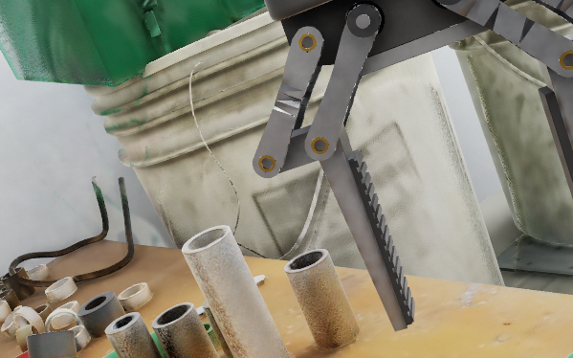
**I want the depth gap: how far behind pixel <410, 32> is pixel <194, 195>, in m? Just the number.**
0.442

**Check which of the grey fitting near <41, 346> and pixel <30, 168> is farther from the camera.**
pixel <30, 168>

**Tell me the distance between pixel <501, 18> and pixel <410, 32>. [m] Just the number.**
0.028

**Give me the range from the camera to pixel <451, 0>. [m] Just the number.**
0.276

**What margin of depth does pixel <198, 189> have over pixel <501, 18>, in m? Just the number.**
0.445

